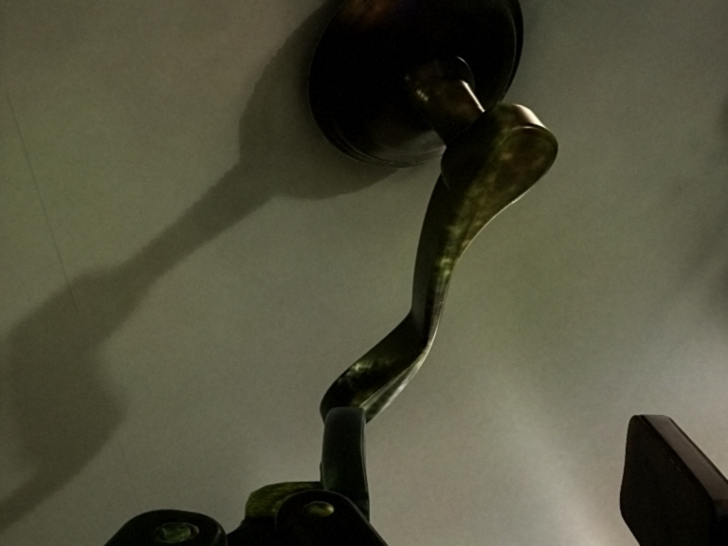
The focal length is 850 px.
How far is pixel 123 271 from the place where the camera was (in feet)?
0.875

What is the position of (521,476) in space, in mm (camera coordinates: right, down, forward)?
(89, 115, 480)

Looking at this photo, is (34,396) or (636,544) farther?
(636,544)

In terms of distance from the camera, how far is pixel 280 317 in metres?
0.308

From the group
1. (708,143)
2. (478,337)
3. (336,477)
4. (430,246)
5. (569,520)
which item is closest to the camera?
(336,477)

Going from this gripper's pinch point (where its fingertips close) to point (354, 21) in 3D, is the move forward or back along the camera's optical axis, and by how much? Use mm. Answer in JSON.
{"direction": "forward", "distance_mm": 53}

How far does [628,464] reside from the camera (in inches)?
6.44

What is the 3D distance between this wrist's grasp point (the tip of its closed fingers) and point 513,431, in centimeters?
27.8

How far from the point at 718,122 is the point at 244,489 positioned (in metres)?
0.252

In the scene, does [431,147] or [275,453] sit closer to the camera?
[431,147]

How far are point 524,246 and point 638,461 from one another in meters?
0.176

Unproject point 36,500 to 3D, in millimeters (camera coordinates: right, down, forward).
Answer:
(-130, 90, 337)

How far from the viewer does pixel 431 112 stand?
22.3cm

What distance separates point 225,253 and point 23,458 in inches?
4.62

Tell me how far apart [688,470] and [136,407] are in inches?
8.90

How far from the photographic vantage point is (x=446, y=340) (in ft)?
1.170

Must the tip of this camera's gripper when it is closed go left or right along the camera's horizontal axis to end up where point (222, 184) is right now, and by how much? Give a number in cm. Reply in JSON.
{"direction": "left", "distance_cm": 6.9}

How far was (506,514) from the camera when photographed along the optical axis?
511mm

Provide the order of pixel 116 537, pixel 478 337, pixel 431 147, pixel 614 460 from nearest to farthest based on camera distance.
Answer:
1. pixel 116 537
2. pixel 431 147
3. pixel 478 337
4. pixel 614 460

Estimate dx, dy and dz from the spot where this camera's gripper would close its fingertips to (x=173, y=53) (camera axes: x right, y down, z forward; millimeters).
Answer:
(-75, -92, 52)

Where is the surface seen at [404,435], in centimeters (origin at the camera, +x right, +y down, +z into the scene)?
(1.9, 7.7, 40.1)

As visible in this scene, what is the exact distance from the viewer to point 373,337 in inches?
13.27

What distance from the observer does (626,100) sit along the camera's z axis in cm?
29.0

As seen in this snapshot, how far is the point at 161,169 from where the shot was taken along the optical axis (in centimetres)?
24.4

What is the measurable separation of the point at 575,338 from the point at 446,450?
88mm

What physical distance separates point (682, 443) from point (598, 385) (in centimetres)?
29.3
